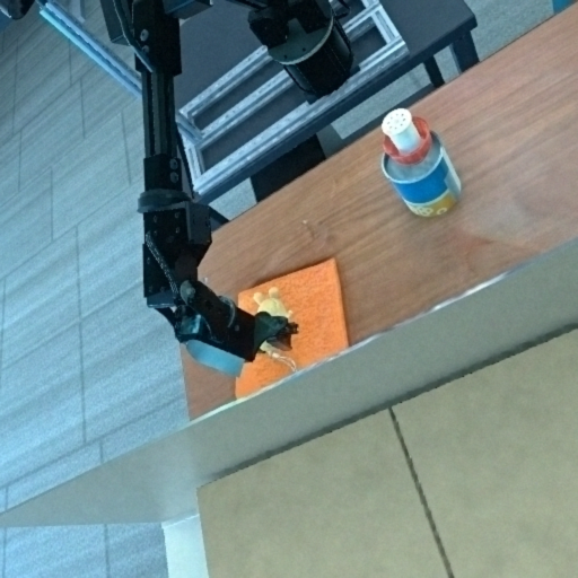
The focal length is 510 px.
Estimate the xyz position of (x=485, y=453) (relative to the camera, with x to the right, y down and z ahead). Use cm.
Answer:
(17.0, 14.2, 43.9)

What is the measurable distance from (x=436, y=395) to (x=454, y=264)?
0.145m

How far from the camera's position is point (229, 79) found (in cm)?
86.4

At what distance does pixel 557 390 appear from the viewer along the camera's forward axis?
42.7 cm

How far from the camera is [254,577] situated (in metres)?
0.508

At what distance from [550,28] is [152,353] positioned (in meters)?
1.478

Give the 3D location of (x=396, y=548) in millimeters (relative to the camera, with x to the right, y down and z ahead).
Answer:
(96, 230, 449)

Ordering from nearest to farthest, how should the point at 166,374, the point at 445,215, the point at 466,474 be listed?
the point at 466,474
the point at 445,215
the point at 166,374

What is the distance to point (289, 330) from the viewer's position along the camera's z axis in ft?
1.677

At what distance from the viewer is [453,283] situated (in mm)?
532

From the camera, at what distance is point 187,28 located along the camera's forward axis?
40.76 inches

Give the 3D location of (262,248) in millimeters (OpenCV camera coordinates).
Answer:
(-36, -54, 687)

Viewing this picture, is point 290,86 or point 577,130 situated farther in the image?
point 290,86

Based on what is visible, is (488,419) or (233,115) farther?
(233,115)

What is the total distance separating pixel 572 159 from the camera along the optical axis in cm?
51.2

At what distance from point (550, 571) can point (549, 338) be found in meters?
0.192

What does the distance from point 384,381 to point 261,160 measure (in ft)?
1.518

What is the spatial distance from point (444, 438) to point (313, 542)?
0.534 feet

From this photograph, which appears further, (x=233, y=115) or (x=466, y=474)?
(x=233, y=115)

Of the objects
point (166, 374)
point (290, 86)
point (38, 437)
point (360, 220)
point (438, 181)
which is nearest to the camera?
point (438, 181)

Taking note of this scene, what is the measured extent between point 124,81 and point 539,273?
2.066ft

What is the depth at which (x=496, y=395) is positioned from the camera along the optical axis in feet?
1.477

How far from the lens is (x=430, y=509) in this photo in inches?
17.56
